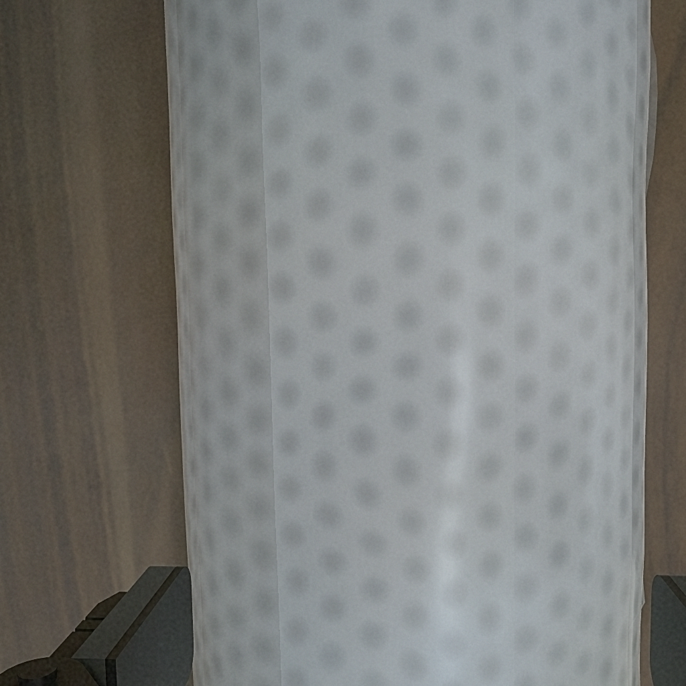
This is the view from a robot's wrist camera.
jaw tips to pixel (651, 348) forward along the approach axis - 15 centimeters
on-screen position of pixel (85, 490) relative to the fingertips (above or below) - above
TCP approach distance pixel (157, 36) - 12 centimeters
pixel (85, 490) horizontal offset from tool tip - 12 centimeters to the left
